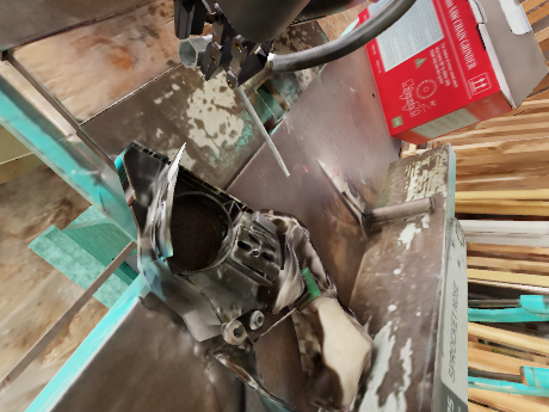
For the crumpled rag at pixel column 328, row 371 versus the grey chainsaw guide bar at pixel column 452, row 305, the deeper object is the grey chainsaw guide bar.
When the spot at column 370, row 266 and the black machine cover at pixel column 190, row 263 are compared by camera distance, the farther is the spot at column 370, row 266.
The spot at column 426, row 120 sits 713 mm from the camera.
The camera depth at the spot at column 60, row 47 is 241 mm.
The spot at column 297, row 55 is at a depth of 409 mm.
The spot at column 281, row 69 sits deeper in the scene than the spot at column 205, row 244, by 131 mm.
